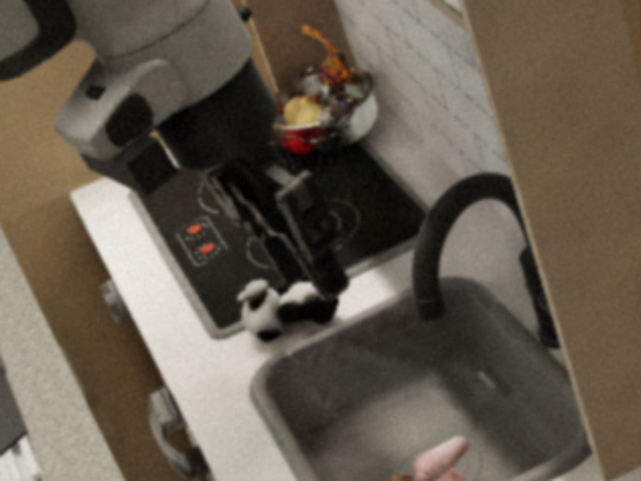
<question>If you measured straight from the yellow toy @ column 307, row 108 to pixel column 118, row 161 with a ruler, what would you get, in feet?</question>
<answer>1.4 feet.</answer>
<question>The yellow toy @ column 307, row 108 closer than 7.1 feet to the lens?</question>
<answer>Yep.</answer>
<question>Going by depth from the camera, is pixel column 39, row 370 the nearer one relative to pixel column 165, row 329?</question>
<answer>Nope.</answer>
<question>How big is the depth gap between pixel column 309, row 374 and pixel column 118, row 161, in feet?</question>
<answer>0.7 feet.</answer>
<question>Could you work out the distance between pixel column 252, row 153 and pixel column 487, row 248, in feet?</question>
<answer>0.9 feet.</answer>
